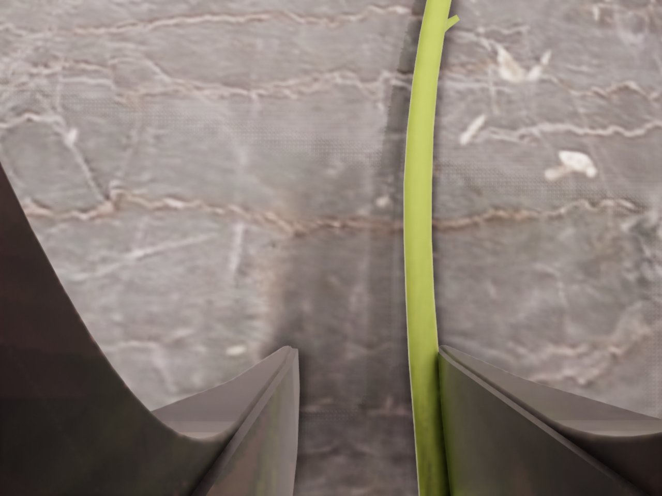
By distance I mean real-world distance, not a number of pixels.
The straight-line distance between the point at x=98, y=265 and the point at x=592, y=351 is 3.9 in.
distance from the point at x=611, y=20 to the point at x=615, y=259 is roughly 2.2 in
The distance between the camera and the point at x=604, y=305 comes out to 6.0 in.
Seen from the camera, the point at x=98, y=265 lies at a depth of 5.6 in.
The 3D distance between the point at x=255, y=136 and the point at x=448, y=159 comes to 1.6 in.
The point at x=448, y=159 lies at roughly 6.2 in from the camera.
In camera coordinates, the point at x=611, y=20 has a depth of 6.7 in.
